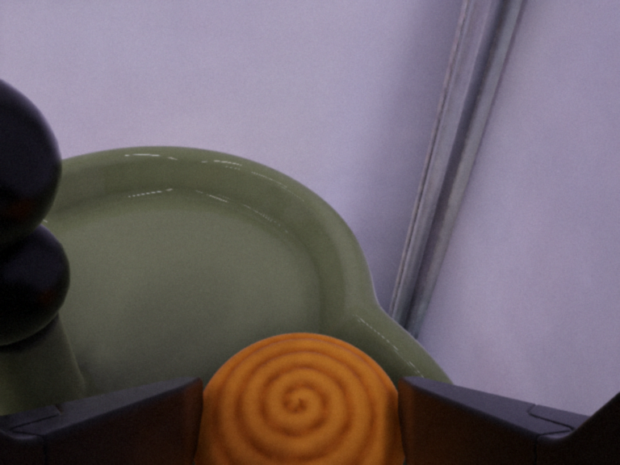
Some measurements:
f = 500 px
Looking at pixel (162, 313) and pixel (284, 105), the camera sits closer to pixel (162, 313).
The segment joining pixel (352, 43) and pixel (162, 313) has a length of 280 millimetres.
Pixel (497, 69) appears at a camera distance of 334 millimetres.
